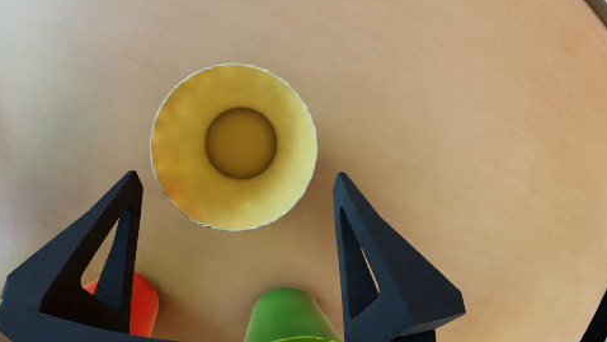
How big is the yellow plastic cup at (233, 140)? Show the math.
Physical size ≈ 7.8 cm
Endpoints: (233, 63), (233, 231)
Size in the image = 231 - 63 = 168 px
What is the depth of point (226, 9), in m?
0.216
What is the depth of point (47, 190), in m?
0.216
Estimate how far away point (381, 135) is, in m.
0.219
